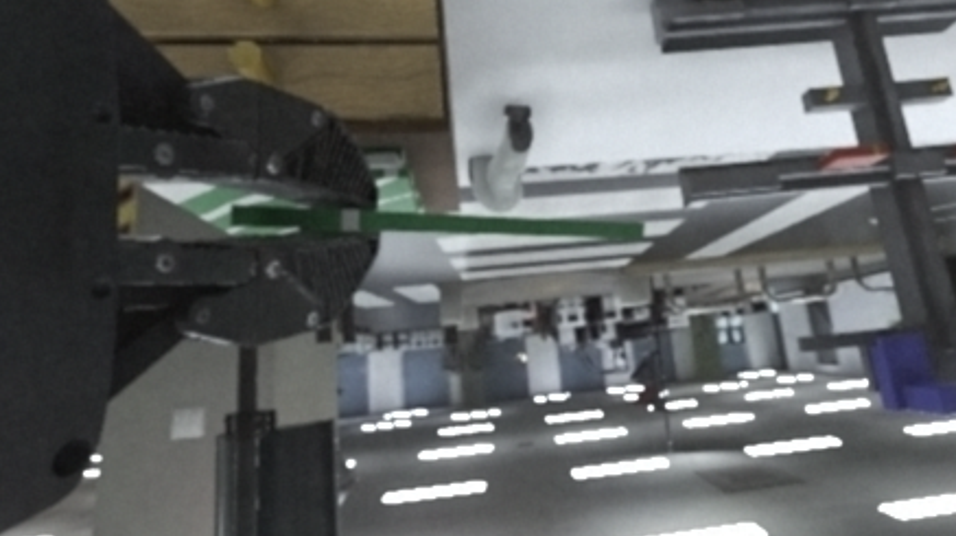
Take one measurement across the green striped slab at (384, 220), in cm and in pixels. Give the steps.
Actual size ≈ 14.9 cm
Edge pixels: (229, 215), (644, 229)
Apparent size = √((644 − 229)² + (229 − 215)²) = 415 px
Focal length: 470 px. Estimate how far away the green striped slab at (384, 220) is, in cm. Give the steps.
Distance = focal length × actual size / apparent size = 470 × 14.9 / 415 = 16.9 cm
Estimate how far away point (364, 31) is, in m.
0.297
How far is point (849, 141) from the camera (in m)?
0.730
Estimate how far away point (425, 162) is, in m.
0.340
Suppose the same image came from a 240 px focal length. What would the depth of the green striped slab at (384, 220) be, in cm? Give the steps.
Distance = focal length × actual size / apparent size = 240 × 14.9 / 415 = 8.6 cm
